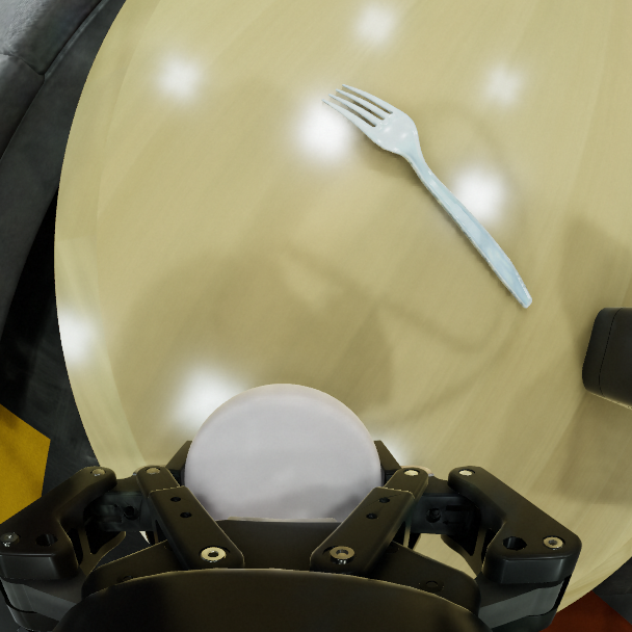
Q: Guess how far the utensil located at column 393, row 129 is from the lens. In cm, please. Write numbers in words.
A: sixteen centimetres
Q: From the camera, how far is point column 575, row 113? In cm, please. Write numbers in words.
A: nineteen centimetres
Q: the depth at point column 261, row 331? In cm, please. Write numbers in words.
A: eighteen centimetres
